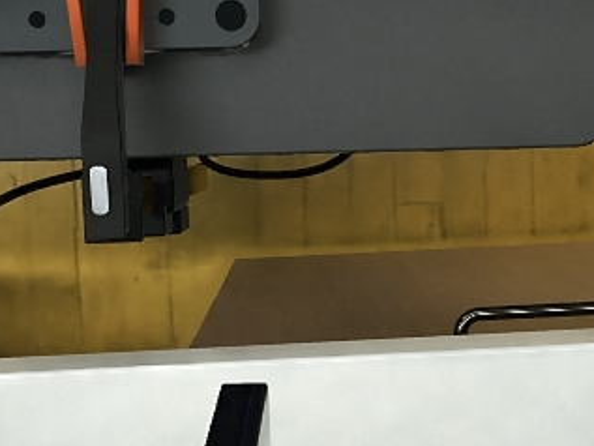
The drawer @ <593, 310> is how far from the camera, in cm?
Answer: 57.4 centimetres
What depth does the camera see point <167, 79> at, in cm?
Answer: 42.8 centimetres
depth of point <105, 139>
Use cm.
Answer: 38.5 centimetres
